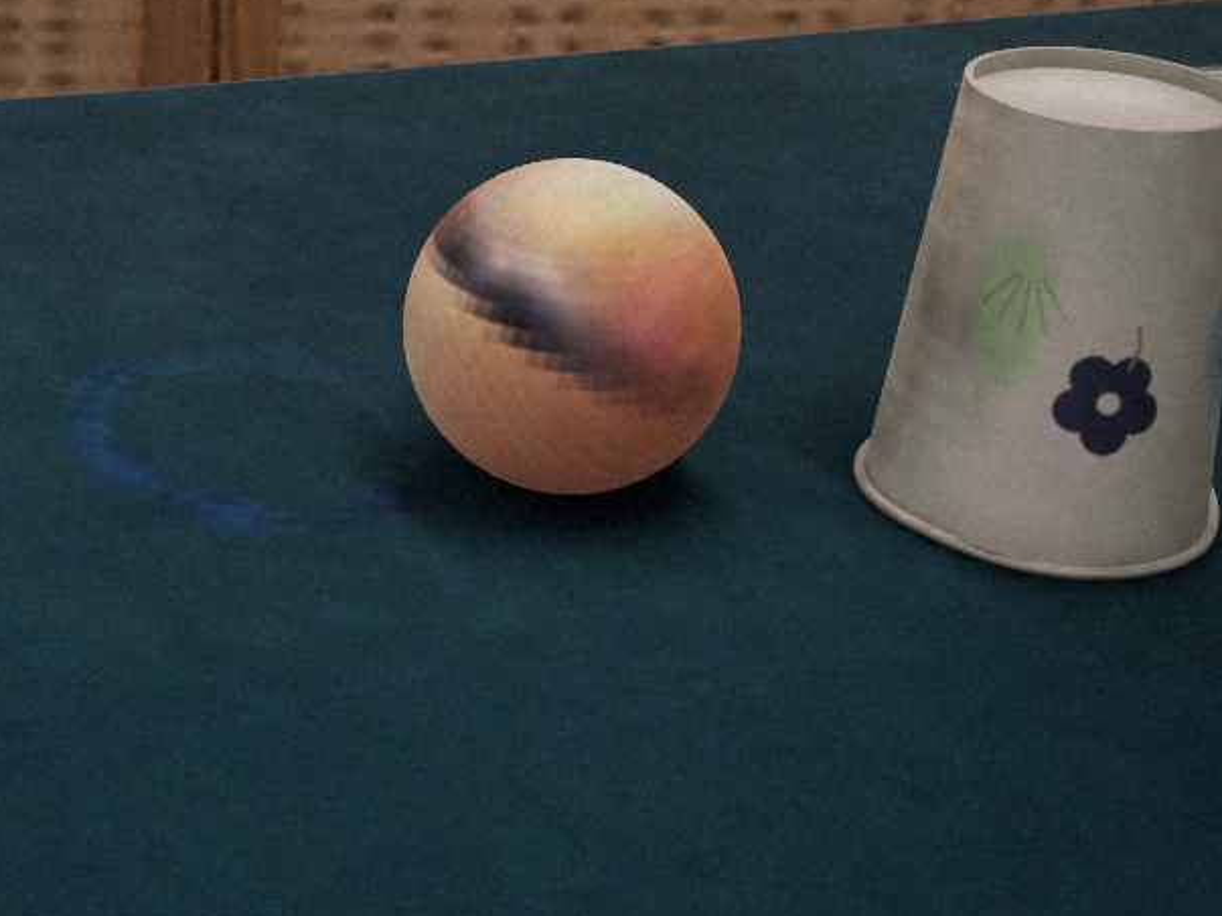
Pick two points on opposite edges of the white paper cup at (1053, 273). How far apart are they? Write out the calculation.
Physical size: about 10.4 cm
Endpoints: (1029, 573), (1072, 46)
Size in pixels = sqrt((1072 - 1029)^2 + (573 - 46)^2) = 529 px
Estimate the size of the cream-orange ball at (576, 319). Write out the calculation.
Physical size: about 6.3 cm
Endpoints: (452, 445), (690, 206)
Size in pixels = sqrt((690 - 452)^2 + (445 - 206)^2) = 337 px
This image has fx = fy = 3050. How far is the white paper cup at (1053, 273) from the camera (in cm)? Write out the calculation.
Depth = focal length * physical size / size in pixels = 3050 * 10.4 / 529 = 60.0 cm
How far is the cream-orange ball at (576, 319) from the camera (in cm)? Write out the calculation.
Depth = focal length * physical size / size in pixels = 3050 * 6.3 / 337 = 57.0 cm
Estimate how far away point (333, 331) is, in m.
0.662
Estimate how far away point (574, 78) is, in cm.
84.4
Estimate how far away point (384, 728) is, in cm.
50.2
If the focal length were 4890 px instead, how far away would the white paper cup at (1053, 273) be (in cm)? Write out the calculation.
Depth = focal length * physical size / size in pixels = 4890 * 10.4 / 529 = 96.1 cm
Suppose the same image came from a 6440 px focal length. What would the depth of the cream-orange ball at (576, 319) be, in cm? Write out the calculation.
Depth = focal length * physical size / size in pixels = 6440 * 6.3 / 337 = 120.4 cm
